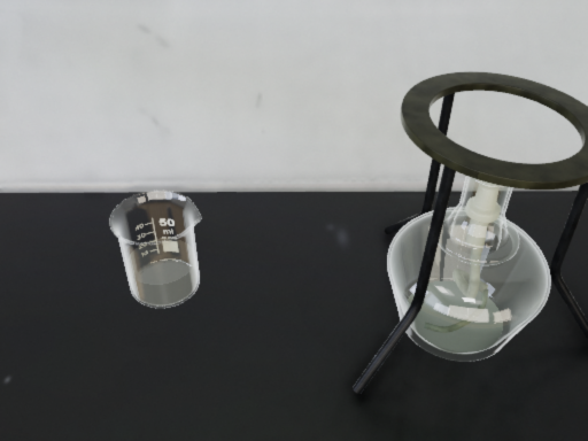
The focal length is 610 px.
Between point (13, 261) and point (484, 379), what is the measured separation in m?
0.320

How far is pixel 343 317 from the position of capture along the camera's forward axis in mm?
386

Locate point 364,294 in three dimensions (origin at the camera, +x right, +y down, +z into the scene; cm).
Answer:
(4.7, 4.9, 40.1)

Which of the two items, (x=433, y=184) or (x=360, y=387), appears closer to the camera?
(x=360, y=387)

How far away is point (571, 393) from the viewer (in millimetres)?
345

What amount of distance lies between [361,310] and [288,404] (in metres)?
0.084

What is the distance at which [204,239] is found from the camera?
441 millimetres

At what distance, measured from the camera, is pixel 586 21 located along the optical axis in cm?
42.7

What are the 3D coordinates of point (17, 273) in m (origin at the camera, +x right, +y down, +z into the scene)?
(-0.188, 0.036, 0.412)

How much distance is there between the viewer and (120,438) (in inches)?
12.61

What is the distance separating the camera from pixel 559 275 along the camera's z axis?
347mm

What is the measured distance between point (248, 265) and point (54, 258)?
0.447ft

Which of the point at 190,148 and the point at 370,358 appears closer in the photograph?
the point at 370,358

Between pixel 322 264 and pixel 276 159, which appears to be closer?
pixel 322 264

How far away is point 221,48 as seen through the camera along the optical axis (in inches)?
16.90

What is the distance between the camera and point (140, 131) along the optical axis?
470 millimetres

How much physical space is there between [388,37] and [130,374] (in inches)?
11.16
